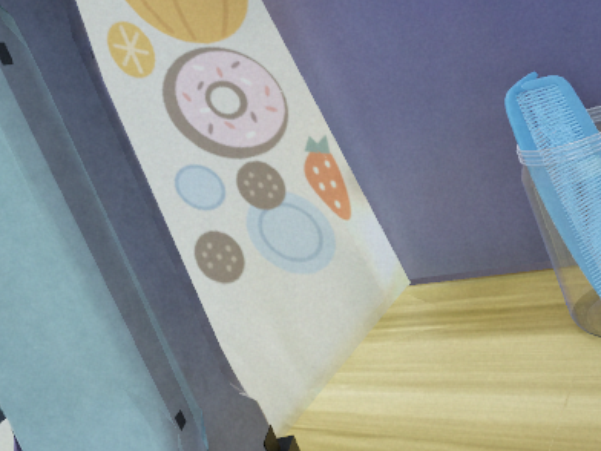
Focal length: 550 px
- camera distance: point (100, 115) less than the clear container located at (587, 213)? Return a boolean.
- True
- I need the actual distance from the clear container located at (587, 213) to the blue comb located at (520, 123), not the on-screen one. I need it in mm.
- 84 mm
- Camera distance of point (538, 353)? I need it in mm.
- 422 mm
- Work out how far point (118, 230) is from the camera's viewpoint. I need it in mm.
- 145 mm
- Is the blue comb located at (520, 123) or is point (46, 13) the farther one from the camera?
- The blue comb located at (520, 123)
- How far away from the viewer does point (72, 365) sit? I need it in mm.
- 143 mm
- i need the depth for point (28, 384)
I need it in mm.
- 148 mm
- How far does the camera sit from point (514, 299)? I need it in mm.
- 513 mm
